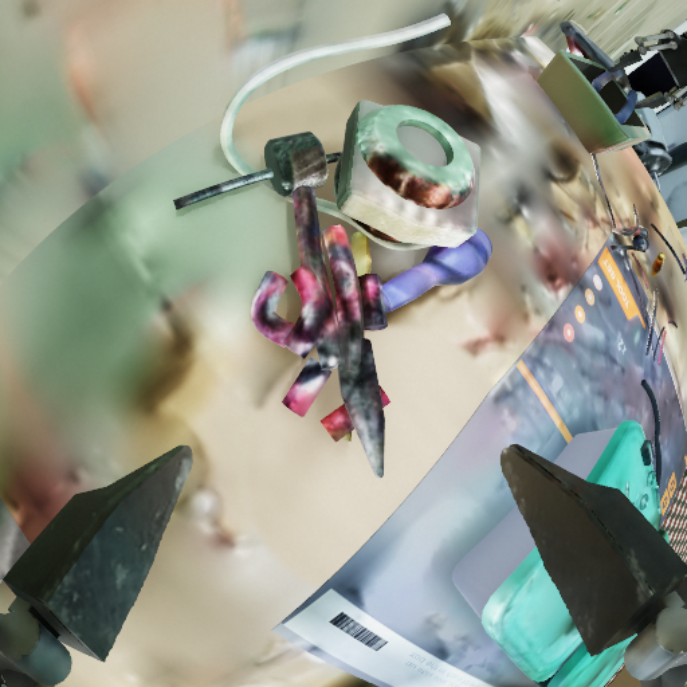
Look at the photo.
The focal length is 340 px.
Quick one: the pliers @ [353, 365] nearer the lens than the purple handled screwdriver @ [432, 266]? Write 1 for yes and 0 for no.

1

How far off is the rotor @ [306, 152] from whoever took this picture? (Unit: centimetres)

Roughly 16.8 centimetres from the viewpoint.

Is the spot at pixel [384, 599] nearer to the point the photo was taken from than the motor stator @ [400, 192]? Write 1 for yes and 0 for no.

0

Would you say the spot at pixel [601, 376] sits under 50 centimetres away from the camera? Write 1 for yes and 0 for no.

1

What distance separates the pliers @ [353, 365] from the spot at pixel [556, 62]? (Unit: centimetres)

Around 43.5 centimetres, point to point.

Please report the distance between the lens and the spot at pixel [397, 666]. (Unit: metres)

0.173 metres.

